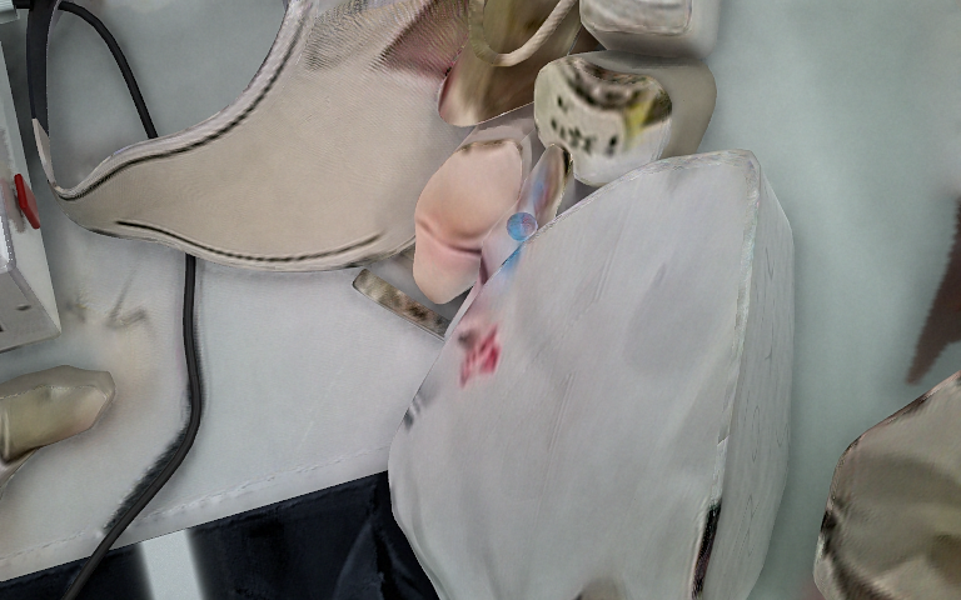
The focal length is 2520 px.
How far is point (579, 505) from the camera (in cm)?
129.4
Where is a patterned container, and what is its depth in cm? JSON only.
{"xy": [602, 119], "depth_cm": 138.1}
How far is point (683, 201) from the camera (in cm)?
136.2
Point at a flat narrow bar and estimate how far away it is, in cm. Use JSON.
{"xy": [373, 281], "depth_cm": 143.2}
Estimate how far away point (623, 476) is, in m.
1.293
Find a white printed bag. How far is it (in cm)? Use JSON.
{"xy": [646, 443], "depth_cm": 129.8}
